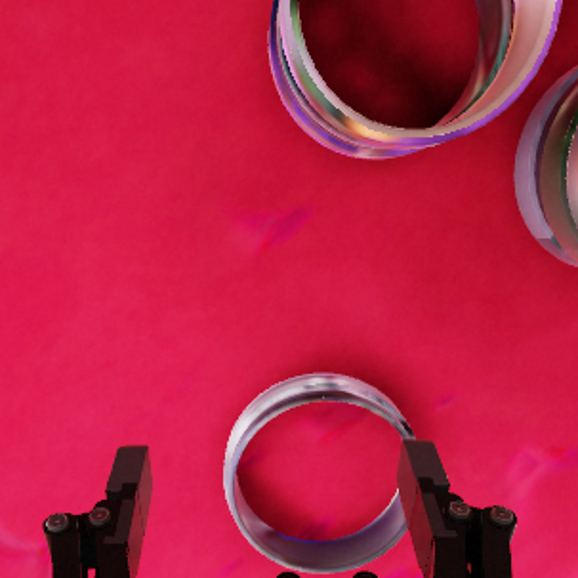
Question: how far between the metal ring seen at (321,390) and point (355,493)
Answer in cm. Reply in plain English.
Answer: The distance of the metal ring seen at (321,390) from point (355,493) is about 5.1 cm.

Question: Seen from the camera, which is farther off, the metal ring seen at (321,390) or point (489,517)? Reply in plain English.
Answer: Between the metal ring seen at (321,390) and point (489,517), the more distant from the lens is the metal ring seen at (321,390).

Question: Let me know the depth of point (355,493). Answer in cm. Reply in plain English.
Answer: Point (355,493) sits 24.8 cm from the camera.

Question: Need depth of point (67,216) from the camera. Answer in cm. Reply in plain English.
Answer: In camera coordinates, point (67,216) has a depth of 22.8 cm.

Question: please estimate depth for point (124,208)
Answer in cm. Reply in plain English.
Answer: Measured from the camera, point (124,208) is 22.9 cm away.

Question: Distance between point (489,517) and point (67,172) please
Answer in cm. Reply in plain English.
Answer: The distance separating point (489,517) and point (67,172) is roughly 17.3 cm.

